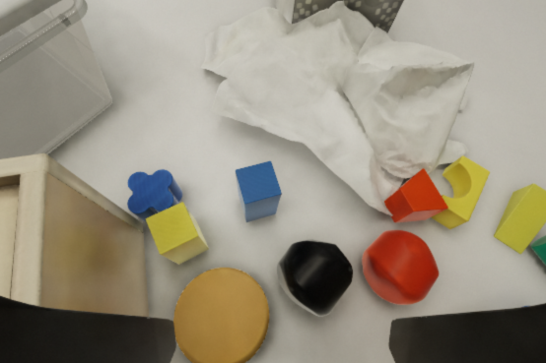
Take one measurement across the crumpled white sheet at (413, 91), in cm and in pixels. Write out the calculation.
Actual size ≈ 13.3 cm
Edges: (386, 169), (430, 46)
Size in the image = √((430 − 386)² + (169 − 46)²) = 131 px
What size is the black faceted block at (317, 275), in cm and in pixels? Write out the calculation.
Actual size ≈ 5.4 cm
Edges: (285, 252), (343, 293)
Size in the image = √((343 − 285)² + (293 − 252)²) = 71 px
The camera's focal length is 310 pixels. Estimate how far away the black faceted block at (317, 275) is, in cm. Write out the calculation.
Depth = focal length × actual size / size in the image = 310 × 5.4 / 71 = 23.6 cm
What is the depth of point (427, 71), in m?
0.263
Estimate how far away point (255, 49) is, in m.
0.300
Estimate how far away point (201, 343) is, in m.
0.231
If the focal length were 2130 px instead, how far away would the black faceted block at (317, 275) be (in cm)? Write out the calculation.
Depth = focal length × actual size / size in the image = 2130 × 5.4 / 71 = 162.0 cm
